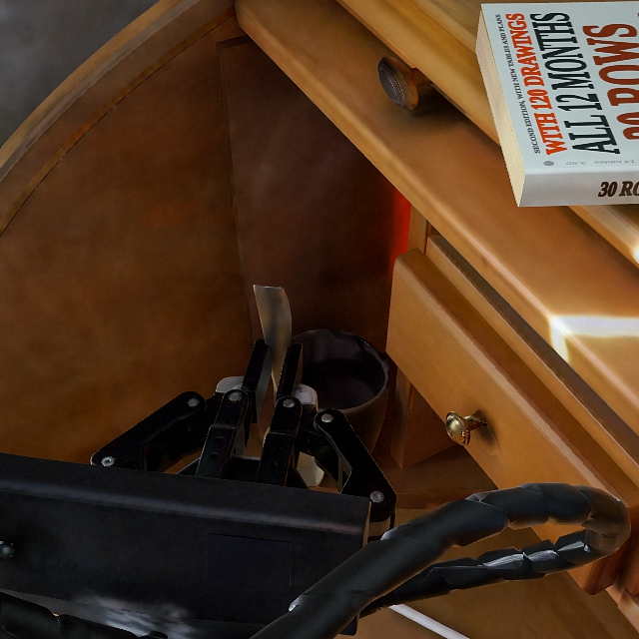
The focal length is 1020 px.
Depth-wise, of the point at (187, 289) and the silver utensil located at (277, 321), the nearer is the silver utensil located at (277, 321).
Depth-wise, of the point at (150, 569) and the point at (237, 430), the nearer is the point at (150, 569).
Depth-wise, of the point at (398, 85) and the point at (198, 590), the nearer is the point at (198, 590).
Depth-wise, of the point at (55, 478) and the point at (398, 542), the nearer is the point at (398, 542).
